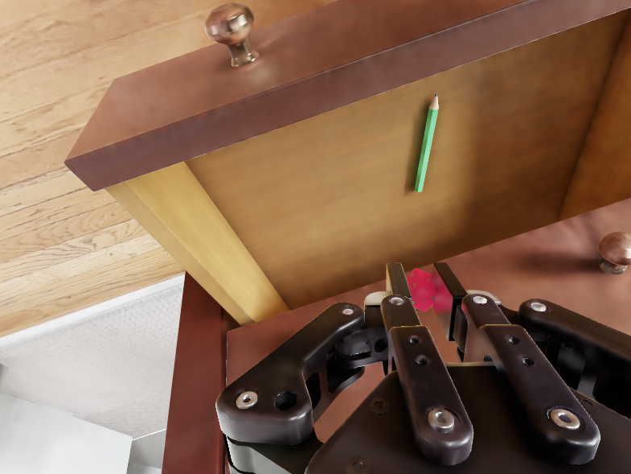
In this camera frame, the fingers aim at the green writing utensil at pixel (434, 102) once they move up.
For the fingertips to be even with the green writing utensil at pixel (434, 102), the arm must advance 0.120m.
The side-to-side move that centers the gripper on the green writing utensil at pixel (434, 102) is 0.028m right.
